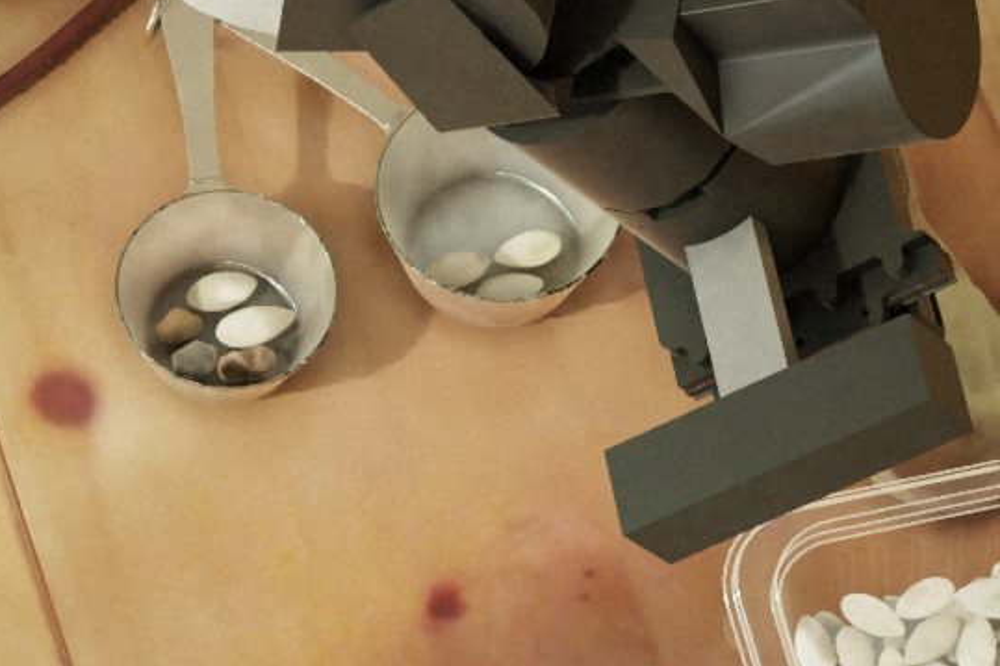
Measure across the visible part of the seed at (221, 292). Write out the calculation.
True span ~ 1.8 cm
Edge pixels: (187, 292), (252, 292)
Span in pixels = 252 - 187 = 65 px
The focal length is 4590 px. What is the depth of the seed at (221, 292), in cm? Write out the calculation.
Depth = focal length * true span / span in pixels = 4590 * 1.8 / 65 = 127.1 cm
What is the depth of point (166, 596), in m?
1.26
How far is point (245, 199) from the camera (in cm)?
128.6
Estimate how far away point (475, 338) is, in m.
1.30
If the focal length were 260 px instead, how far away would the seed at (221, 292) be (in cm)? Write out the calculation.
Depth = focal length * true span / span in pixels = 260 * 1.8 / 65 = 7.2 cm
